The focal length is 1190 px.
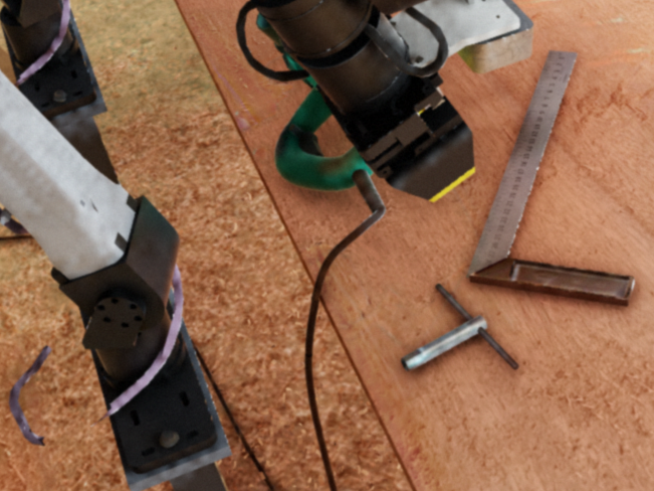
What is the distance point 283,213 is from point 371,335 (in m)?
0.166

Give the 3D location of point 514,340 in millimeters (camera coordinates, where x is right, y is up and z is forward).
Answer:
(146, -74, 924)

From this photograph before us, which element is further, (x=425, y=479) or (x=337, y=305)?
(x=337, y=305)

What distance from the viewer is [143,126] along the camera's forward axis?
2319 millimetres

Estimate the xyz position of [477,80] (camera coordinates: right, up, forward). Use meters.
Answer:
(0.145, 0.158, 1.145)

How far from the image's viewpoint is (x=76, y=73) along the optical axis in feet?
4.041

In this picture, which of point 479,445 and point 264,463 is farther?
point 264,463

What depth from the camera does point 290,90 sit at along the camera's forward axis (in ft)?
3.875

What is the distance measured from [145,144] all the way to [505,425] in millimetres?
1525

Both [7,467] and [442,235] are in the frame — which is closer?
[442,235]

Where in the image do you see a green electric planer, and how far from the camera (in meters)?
(290, 152), 1.066 meters

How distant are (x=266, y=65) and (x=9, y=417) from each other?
0.935 meters

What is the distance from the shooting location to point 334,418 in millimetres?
1783

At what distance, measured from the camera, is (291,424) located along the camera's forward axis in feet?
5.868

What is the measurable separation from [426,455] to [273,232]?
1229mm

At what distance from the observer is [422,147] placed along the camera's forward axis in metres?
0.730

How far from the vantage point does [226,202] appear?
2.141 m

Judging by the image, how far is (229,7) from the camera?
1296 millimetres
